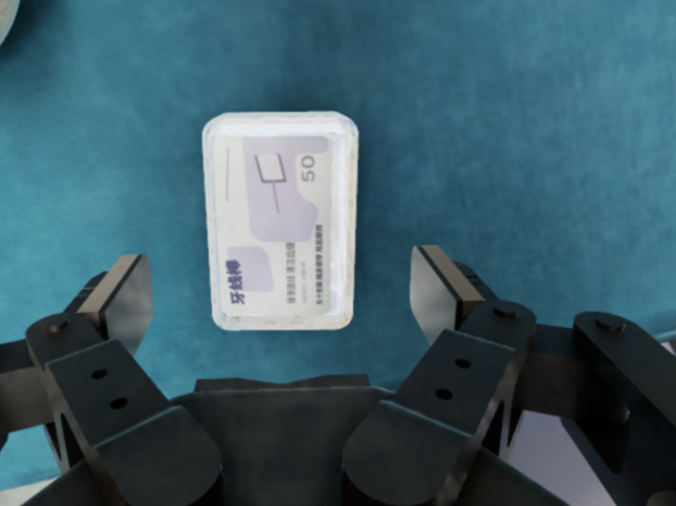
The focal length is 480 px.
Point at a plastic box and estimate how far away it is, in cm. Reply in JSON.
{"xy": [273, 209], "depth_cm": 18.7}
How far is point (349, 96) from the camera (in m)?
0.21
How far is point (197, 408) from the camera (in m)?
0.08
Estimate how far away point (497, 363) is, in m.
0.08
